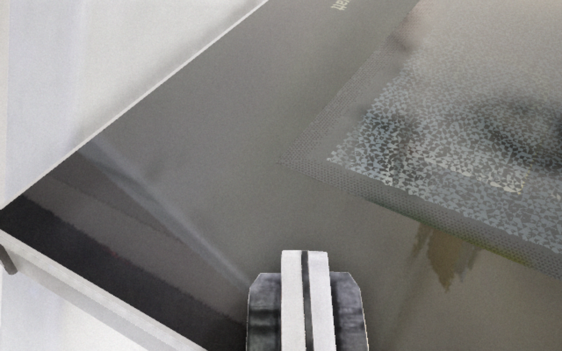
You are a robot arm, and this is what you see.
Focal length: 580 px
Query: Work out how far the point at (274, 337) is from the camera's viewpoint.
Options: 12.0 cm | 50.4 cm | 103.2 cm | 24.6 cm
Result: 12.0 cm
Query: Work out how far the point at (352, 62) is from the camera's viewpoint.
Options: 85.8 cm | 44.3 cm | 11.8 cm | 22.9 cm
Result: 22.9 cm
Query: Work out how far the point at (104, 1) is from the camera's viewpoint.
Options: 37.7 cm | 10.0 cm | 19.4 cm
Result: 19.4 cm
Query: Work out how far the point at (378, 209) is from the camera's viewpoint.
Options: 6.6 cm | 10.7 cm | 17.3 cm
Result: 17.3 cm
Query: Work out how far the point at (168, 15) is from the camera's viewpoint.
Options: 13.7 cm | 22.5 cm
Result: 22.5 cm
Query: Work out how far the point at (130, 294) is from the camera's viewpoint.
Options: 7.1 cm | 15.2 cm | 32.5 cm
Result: 15.2 cm
